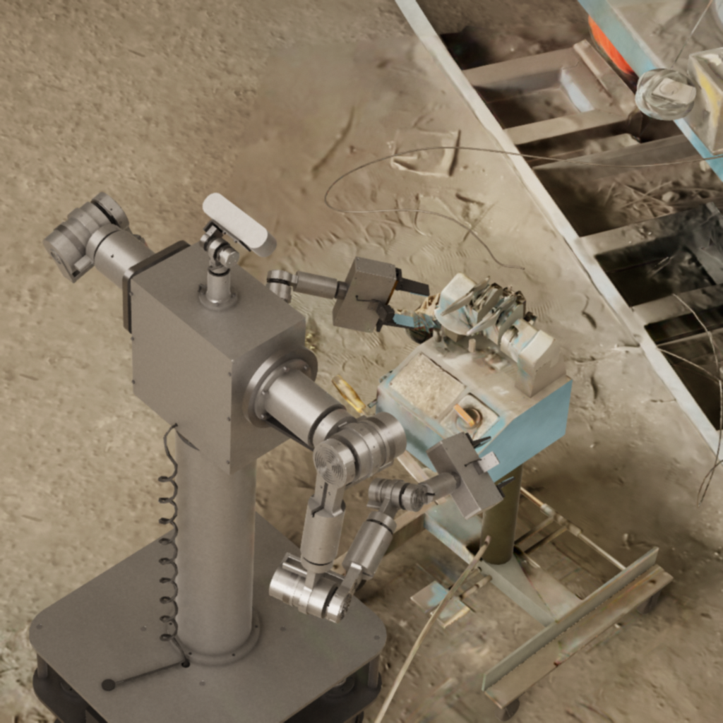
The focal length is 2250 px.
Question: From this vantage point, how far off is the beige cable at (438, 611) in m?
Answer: 5.02 metres

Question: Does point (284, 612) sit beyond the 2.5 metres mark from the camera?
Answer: yes

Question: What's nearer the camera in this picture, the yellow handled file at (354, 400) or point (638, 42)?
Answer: the yellow handled file at (354, 400)

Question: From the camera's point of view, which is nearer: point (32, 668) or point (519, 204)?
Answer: point (32, 668)

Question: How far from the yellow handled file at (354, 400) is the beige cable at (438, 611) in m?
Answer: 0.62 metres

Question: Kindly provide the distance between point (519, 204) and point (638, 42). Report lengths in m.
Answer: 0.90 metres

